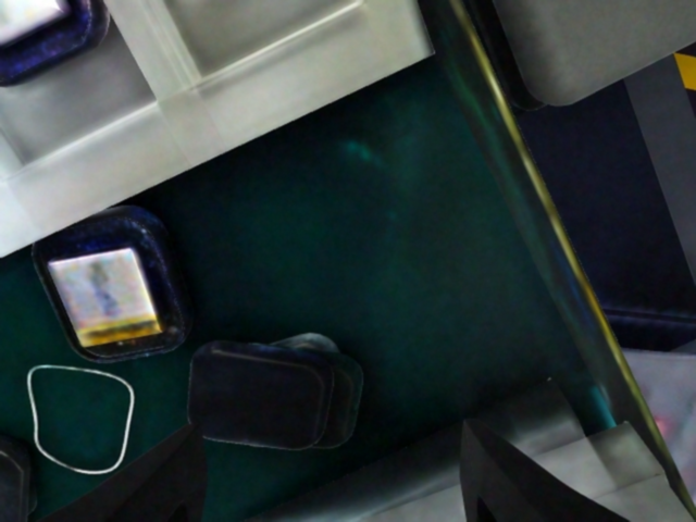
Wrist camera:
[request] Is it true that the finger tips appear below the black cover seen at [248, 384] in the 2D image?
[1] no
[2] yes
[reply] [2] yes
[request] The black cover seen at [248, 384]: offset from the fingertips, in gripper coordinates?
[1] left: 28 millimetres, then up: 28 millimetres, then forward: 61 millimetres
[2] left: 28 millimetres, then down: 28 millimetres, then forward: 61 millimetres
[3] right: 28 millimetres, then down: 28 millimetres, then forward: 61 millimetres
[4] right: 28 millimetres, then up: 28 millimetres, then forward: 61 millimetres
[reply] [2] left: 28 millimetres, then down: 28 millimetres, then forward: 61 millimetres
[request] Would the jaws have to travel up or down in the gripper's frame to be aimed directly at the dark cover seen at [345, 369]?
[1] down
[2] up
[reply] [1] down
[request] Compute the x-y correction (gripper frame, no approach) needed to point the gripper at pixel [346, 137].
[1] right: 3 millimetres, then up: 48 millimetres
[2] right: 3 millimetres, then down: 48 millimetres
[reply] [1] right: 3 millimetres, then up: 48 millimetres
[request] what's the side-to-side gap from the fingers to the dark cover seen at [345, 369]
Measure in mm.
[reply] right: 3 millimetres
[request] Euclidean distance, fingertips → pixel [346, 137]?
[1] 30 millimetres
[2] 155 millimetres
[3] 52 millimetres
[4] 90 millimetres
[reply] [4] 90 millimetres
